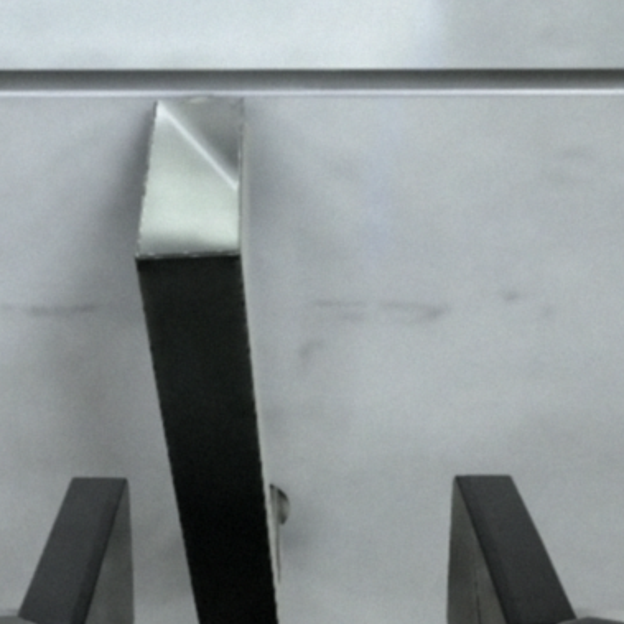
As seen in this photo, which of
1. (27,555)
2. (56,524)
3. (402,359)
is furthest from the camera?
(27,555)

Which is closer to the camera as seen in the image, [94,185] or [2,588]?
[94,185]

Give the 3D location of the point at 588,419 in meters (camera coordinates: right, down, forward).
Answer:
(0.044, 0.017, 0.195)

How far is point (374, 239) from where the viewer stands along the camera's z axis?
17.0 cm

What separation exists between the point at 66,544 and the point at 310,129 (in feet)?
0.208

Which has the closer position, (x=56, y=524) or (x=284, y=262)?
(x=56, y=524)

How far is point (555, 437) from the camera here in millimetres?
198

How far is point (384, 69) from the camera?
159 millimetres

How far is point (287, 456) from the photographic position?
20.0 cm

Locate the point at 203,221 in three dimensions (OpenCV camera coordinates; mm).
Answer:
(-12, -10, 135)

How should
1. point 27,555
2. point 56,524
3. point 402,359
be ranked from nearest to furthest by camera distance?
point 56,524, point 402,359, point 27,555

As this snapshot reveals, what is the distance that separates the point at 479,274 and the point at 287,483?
5.3 cm

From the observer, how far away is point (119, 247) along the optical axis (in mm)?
170

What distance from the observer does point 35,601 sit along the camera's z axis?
11.5 cm

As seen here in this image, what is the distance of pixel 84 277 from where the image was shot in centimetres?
17.4

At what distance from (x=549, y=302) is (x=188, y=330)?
6.4cm

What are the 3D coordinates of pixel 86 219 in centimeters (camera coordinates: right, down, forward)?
(-3.1, -1.3, 16.7)

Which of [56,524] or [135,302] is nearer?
[56,524]

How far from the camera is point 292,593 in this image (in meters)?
0.224

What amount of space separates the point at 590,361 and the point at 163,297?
80 millimetres

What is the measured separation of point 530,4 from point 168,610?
134 mm

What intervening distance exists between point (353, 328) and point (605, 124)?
4.8cm

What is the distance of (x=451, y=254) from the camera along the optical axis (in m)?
0.172
